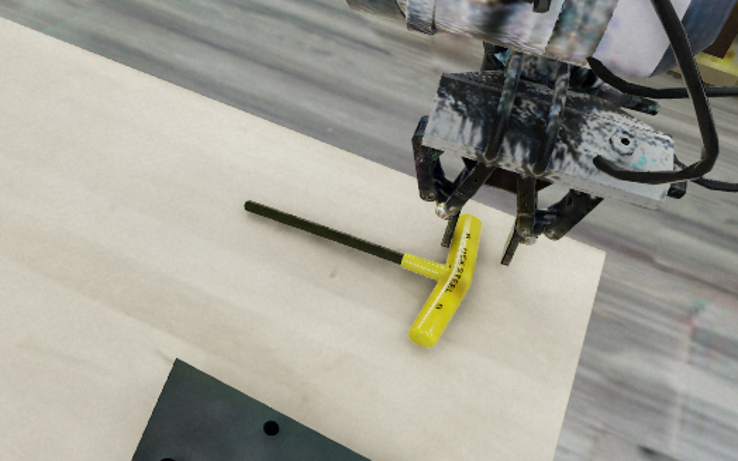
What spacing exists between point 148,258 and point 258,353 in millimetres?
116

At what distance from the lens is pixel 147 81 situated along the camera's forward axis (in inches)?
26.14

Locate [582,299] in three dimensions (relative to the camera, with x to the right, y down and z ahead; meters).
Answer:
(0.168, 0.054, 0.543)

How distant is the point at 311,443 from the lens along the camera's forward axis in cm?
40.6

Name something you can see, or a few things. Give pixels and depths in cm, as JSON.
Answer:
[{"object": "yellow wrench", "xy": [468, 238], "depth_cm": 54.8}]

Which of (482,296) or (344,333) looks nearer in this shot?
(344,333)

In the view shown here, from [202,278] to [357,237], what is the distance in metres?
0.120

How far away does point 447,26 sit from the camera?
0.297 meters

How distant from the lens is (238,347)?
479 mm

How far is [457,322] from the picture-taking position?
51.4 centimetres

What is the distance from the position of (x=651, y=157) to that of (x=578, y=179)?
0.128ft

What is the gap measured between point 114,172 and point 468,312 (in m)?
0.306

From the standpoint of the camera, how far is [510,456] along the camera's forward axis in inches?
17.56

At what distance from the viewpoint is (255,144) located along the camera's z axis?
0.621 metres

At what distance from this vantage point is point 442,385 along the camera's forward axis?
47.6 cm

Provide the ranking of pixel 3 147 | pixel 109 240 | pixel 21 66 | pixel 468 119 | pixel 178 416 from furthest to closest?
pixel 21 66 → pixel 3 147 → pixel 109 240 → pixel 178 416 → pixel 468 119

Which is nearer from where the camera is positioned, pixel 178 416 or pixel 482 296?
pixel 178 416

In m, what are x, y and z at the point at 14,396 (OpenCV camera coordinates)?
(-0.216, 0.102, 0.438)
